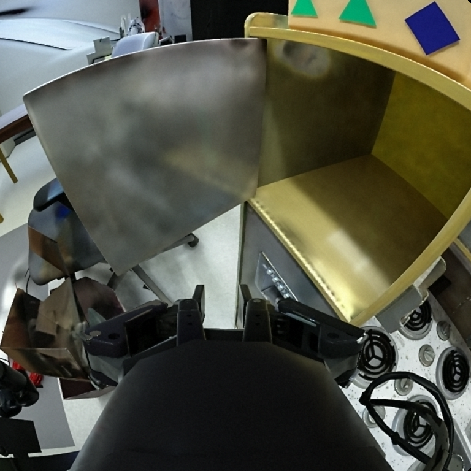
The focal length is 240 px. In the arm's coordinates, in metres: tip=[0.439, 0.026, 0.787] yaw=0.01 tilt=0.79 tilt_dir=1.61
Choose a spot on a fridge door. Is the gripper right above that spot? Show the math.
Fridge door: pixel (116, 144)
Going straight down, the gripper lands at: (226, 379)
Gap right in the picture ≈ -0.090 m
Gap up in the picture ≈ 0.099 m
Picture right, in the arm's axes = (cos(yaw), sin(yaw)) = (cos(0.01), sin(0.01)) = (1.000, 0.010)
Picture up, in the arm's axes = (-sin(yaw), cos(yaw)) = (-0.010, 1.000)
Move = gap right × picture right + gap up × picture up = -0.090 × (1.000, 0.010) + 0.099 × (-0.010, 1.000) = (-0.091, 0.098) m
Goal = tip + move = (0.439, 0.026) + (-0.091, 0.098) = (0.348, 0.124) m
Length of the move = √((-0.091)² + 0.098²) = 0.134 m
Lined up (within 0.02 m)? 0.134 ≥ 0.02, so no
